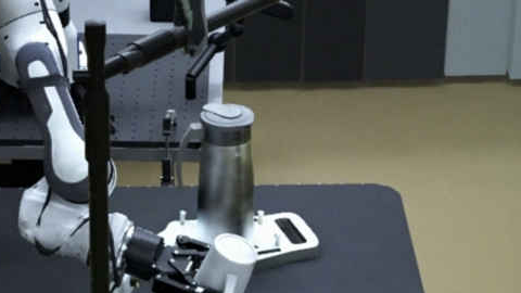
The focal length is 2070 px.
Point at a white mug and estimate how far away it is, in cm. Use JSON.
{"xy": [227, 267], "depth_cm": 316.9}
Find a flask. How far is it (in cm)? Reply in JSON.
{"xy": [224, 216], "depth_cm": 338.6}
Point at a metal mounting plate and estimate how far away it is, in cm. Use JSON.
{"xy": [265, 234], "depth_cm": 348.4}
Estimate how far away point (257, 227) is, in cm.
350.7
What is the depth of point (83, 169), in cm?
312.9
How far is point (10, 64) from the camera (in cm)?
322.6
